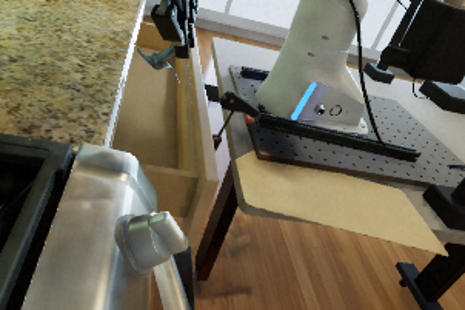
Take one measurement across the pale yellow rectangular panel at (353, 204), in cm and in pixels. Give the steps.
Real size: about 28.0 cm
Endpoints: (238, 175), (424, 222)
Size in pixels = sqrt((424 - 238)^2 + (222 - 175)^2) = 192 px
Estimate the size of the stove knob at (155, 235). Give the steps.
Real size: about 4.1 cm
Endpoints: (129, 249), (177, 225)
Size in pixels = sqrt((177 - 129)^2 + (249 - 225)^2) = 54 px
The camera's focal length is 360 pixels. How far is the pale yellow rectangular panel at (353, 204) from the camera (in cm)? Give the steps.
Depth = focal length * real size / size in pixels = 360 * 28.0 / 192 = 52.5 cm
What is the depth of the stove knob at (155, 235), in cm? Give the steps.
Depth = focal length * real size / size in pixels = 360 * 4.1 / 54 = 27.3 cm
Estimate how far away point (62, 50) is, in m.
0.559
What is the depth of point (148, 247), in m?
0.275
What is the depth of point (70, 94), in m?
0.458
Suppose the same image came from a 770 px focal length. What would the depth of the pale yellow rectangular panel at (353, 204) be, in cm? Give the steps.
Depth = focal length * real size / size in pixels = 770 * 28.0 / 192 = 112.3 cm
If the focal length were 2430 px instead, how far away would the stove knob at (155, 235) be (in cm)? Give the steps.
Depth = focal length * real size / size in pixels = 2430 * 4.1 / 54 = 184.5 cm
